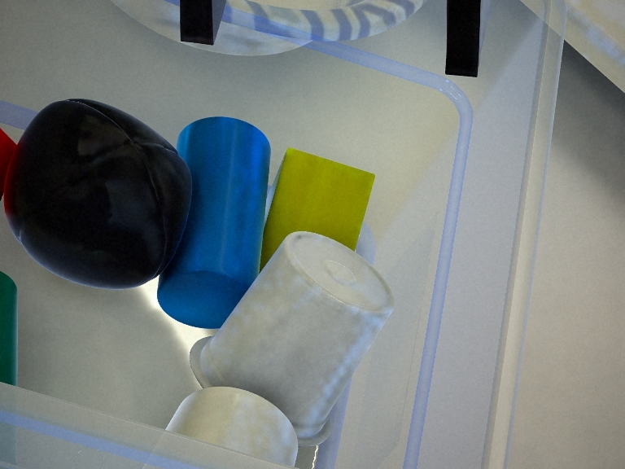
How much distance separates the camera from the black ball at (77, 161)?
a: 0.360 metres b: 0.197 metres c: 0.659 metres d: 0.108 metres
c
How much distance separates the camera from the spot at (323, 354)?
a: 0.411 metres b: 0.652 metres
b
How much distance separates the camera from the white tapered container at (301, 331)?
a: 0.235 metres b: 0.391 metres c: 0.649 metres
c
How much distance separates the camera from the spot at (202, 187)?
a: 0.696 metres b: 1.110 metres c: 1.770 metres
a
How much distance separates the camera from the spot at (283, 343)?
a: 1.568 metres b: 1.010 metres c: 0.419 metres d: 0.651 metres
d
